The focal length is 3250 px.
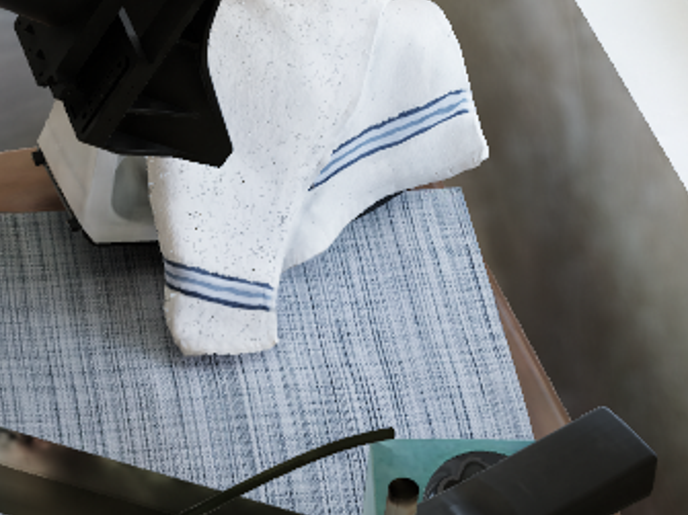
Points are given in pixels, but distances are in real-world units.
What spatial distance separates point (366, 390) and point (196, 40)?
47.0 centimetres

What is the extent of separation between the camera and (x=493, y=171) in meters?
2.187

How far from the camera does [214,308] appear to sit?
6.192 feet

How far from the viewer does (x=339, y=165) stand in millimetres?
1944

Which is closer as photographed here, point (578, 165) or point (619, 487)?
point (619, 487)

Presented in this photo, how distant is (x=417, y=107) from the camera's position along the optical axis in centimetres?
194.5

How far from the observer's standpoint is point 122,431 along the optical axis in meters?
1.830

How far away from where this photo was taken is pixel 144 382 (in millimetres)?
1861

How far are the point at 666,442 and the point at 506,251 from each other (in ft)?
0.932

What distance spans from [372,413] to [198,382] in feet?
0.333

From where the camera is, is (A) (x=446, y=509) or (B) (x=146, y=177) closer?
(A) (x=446, y=509)

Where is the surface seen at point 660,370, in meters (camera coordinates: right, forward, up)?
(0.188, 1.933, -0.067)

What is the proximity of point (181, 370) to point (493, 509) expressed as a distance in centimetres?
33.5

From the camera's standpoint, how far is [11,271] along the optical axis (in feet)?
6.321

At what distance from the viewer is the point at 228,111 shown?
189.9 centimetres

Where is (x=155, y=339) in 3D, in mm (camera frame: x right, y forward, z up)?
(-109, 1890, -48)
